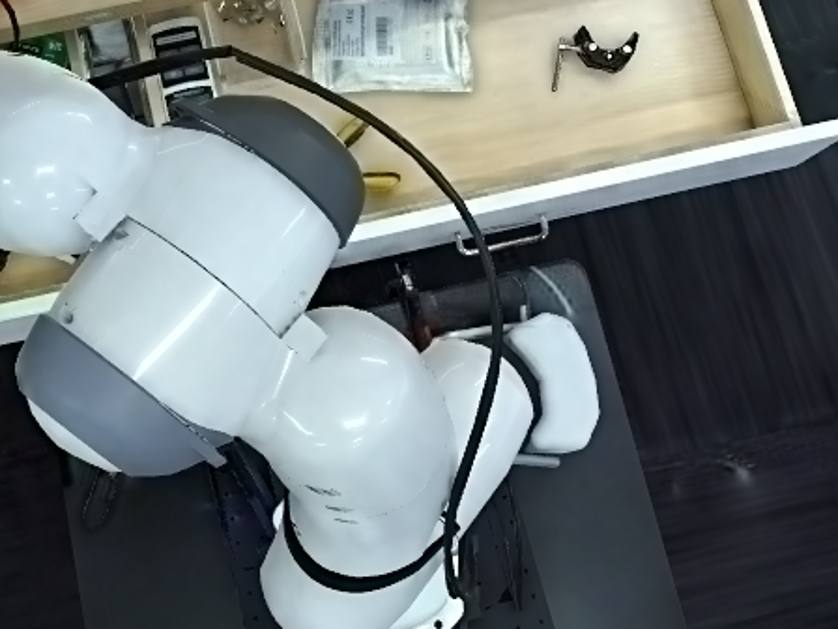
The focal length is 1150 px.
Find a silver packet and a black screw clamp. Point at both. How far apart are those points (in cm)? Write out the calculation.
Silver packet: pixel (354, 23), depth ≈ 138.4 cm
Black screw clamp: pixel (618, 57), depth ≈ 136.5 cm
Difference across the image ≈ 31.4 cm
Depth difference = 138.4 − 136.5 = 1.9 cm
Total distance = √(difference across the image² + depth difference²) = √(31.4² + 1.9²) = 31.5 cm
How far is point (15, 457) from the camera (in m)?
1.981
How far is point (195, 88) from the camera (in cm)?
134.2
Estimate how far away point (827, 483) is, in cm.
198.5
